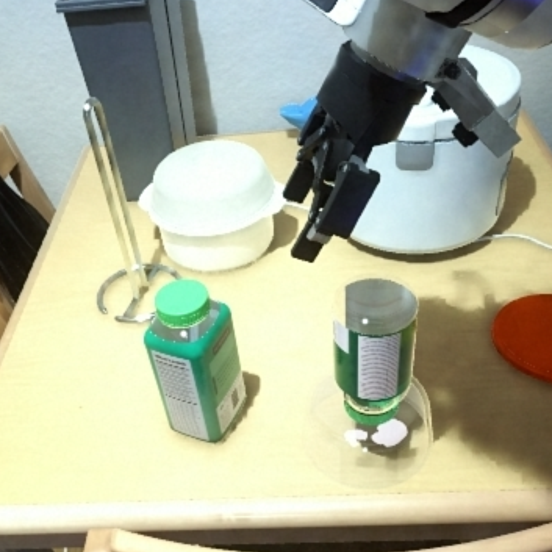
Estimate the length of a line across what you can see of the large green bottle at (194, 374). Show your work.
True span ≈ 10.2 cm
Opposite edges: (158, 386), (240, 361)
Span in the image = √((240 − 158)² + (386 − 361)²) = 86 px
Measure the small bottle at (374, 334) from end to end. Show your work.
True span ≈ 14.7 cm
Opposite edges: (374, 272), (374, 414)
Span in the image = 414 − 272 = 142 px
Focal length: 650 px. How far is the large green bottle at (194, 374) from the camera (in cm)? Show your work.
Depth = focal length × true span ÷ span in the image = 650 × 10.2 ÷ 86 = 77.1 cm
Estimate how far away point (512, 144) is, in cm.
48.9
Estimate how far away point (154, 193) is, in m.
1.00
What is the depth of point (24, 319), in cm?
99.9
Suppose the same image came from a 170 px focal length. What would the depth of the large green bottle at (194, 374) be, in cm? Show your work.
Depth = focal length × true span ÷ span in the image = 170 × 10.2 ÷ 86 = 20.2 cm
